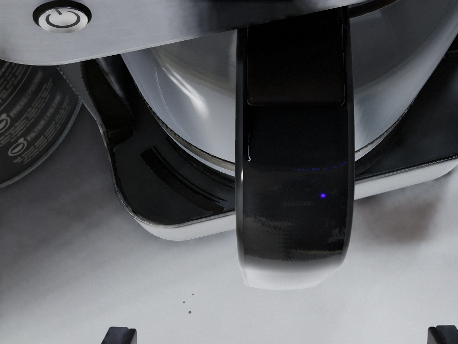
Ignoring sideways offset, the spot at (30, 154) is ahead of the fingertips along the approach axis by 0.187 metres.
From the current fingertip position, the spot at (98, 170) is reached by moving 0.103 metres left, 0.014 metres up and 0.199 metres forward.
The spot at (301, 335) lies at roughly 0.336 metres from the camera.
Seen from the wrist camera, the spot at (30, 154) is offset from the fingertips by 0.137 metres left.
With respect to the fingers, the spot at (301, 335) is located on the right.
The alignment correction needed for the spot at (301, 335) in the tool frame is 0.016 metres right and 0.072 metres down.
